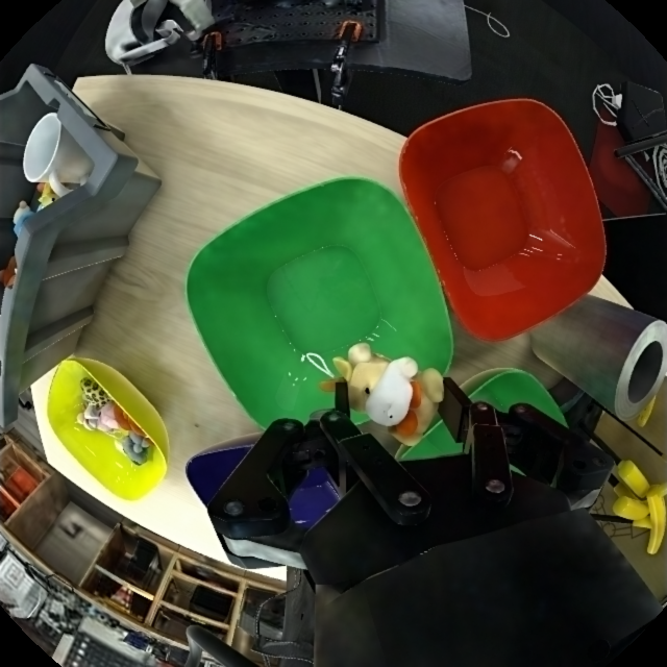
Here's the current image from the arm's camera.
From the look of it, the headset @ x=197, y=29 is 24.3 cm from the camera.
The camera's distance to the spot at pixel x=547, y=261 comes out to 26.0 cm.
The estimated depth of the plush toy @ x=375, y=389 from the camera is 14.8 cm.
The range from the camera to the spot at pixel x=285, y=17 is 26.8 cm.
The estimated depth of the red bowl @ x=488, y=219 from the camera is 27.1 cm.
